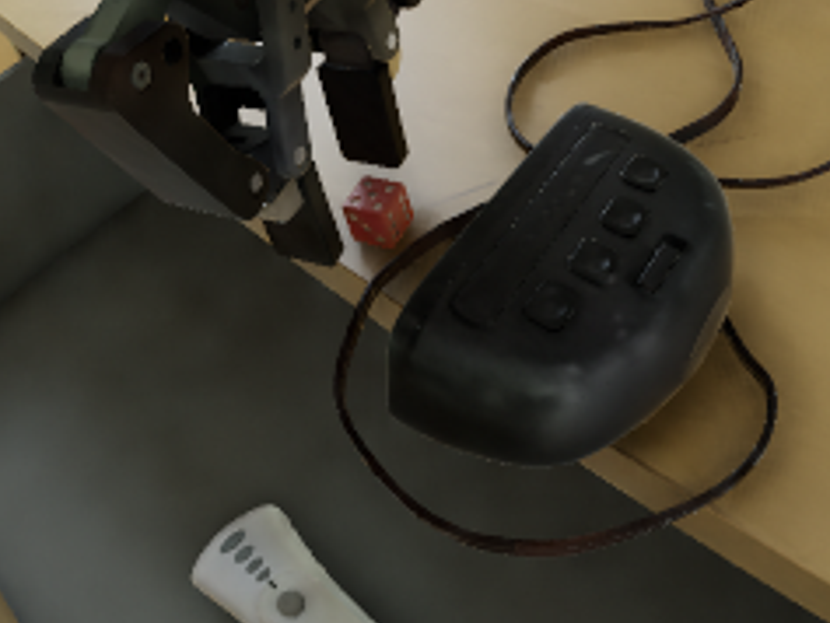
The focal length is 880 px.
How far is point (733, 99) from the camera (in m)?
0.278
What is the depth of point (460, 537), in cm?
18.6
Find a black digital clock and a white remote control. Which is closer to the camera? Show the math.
Black digital clock: pixel (527, 348), depth ≈ 18.4 cm
White remote control: pixel (271, 607), depth ≈ 38.4 cm
Compare the depths: 18.4 < 38.4
Answer: black digital clock
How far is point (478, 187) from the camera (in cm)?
27.8
